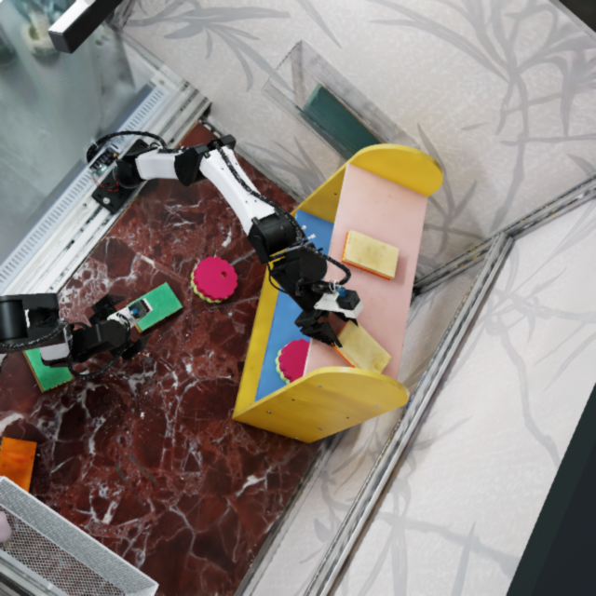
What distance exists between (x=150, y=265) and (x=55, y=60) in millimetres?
546

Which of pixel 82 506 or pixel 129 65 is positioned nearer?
pixel 82 506

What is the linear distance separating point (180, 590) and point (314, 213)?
0.909 meters

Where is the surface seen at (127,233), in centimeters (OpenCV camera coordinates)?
(-39.8, -15.1, 231.6)

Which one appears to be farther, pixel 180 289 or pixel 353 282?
pixel 180 289

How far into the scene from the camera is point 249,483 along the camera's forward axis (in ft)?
7.405

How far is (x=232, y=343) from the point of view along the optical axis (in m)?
2.344

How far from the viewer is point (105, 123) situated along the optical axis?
237.5 cm

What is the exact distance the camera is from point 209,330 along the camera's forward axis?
91.73 inches

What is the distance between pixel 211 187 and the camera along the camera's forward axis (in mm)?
2446

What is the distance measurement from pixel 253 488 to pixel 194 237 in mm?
611

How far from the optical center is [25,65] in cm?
233.4

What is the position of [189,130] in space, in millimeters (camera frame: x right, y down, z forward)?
(-269, -415, 2468)

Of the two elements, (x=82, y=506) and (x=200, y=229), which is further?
(x=200, y=229)

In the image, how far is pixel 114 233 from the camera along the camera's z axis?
7.554 feet

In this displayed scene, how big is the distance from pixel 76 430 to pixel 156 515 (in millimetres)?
252

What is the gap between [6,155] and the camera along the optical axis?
2.248 meters
